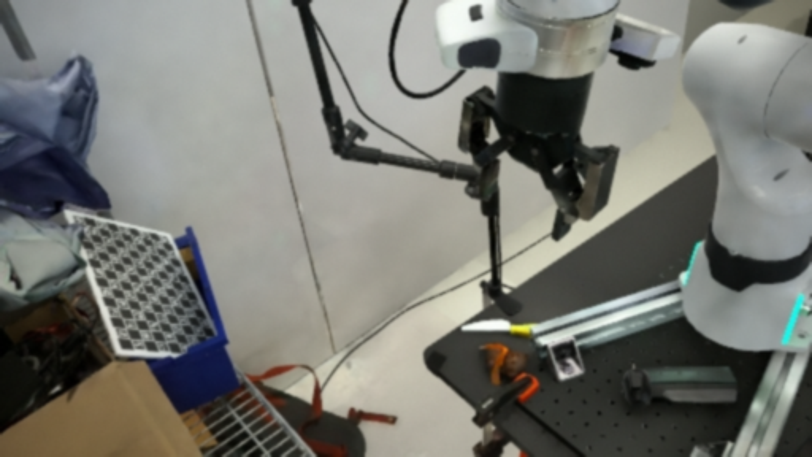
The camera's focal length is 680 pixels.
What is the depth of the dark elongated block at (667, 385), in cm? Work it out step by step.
Real size: about 14.1 cm
Endpoints: (623, 385), (737, 385)
Apparent size = 737 - 623 = 114 px
Depth = focal length * real size / apparent size = 680 * 14.1 / 114 = 84.1 cm
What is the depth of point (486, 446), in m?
0.924
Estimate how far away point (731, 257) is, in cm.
82.7
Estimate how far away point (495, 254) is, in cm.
103.8
